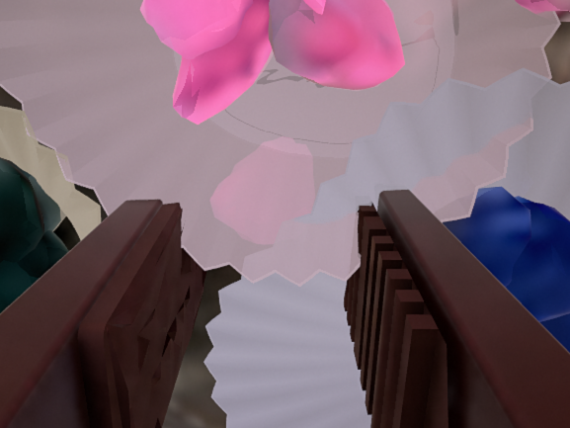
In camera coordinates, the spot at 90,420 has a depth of 38 millimeters.
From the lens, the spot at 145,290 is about 45 millimeters away.
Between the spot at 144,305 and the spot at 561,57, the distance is 70 millimeters.
